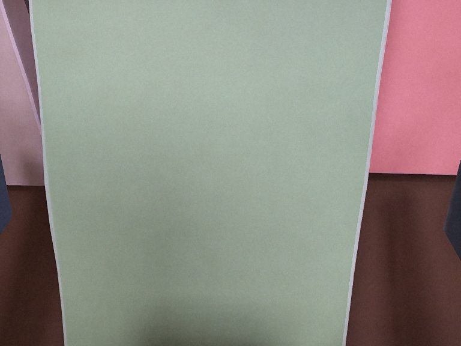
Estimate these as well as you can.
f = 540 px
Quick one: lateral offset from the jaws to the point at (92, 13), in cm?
Left: 1.9 centimeters.

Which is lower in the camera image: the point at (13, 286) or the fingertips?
The point at (13, 286).

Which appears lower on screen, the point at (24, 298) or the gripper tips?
The point at (24, 298).

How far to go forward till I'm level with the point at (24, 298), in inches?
Approximately 0.5 inches.

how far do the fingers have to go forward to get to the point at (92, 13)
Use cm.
Approximately 0.9 centimeters.

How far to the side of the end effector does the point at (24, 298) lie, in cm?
Left: 4.0 centimeters.

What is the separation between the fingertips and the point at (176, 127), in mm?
Approximately 10 millimeters.

